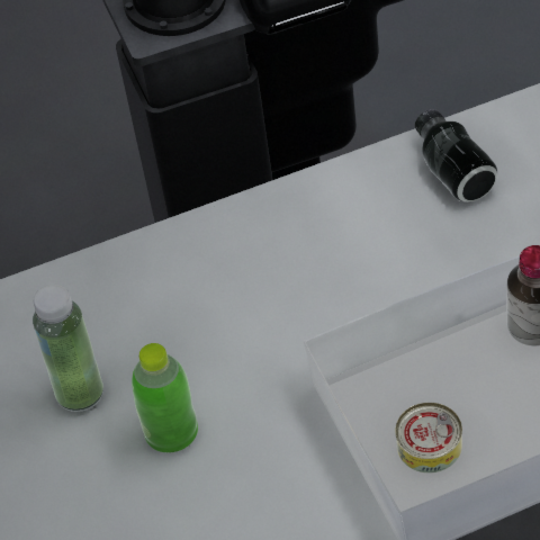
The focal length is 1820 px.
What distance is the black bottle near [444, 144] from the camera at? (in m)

~2.29 m

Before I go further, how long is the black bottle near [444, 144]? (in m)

~0.12 m

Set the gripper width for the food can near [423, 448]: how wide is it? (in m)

~0.07 m

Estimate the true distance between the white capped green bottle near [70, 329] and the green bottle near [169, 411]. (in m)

~0.14 m

